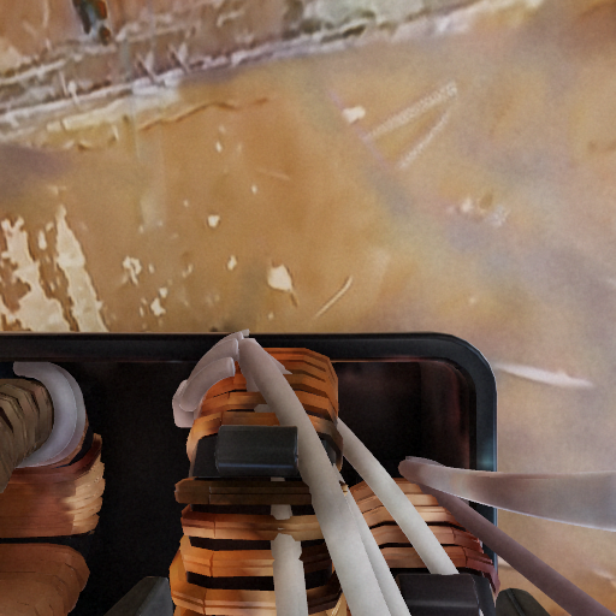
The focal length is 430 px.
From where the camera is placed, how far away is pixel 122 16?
0.737ft

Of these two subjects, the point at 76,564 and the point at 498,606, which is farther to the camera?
the point at 76,564

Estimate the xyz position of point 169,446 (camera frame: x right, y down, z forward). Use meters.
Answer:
(-0.071, 0.071, 0.223)

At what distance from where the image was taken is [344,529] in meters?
0.104

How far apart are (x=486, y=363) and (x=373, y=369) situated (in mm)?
68

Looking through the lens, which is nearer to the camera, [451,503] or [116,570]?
[451,503]

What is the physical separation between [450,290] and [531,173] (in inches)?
2.85

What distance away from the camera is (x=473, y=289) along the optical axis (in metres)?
0.224

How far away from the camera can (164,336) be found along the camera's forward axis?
164 mm

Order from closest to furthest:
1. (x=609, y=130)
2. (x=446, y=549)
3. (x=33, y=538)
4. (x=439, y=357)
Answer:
(x=446, y=549) < (x=439, y=357) < (x=33, y=538) < (x=609, y=130)

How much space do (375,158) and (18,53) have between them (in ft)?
0.636

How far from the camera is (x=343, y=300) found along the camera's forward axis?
22.5 cm

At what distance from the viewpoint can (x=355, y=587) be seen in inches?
3.95

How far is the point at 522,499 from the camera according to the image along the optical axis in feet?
0.233

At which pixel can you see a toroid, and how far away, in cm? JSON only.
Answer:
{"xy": [264, 503], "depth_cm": 10.8}

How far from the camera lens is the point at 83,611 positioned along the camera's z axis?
0.218 metres

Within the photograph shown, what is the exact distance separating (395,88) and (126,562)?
281 millimetres

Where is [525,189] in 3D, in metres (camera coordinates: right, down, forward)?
(0.111, -0.061, 0.223)
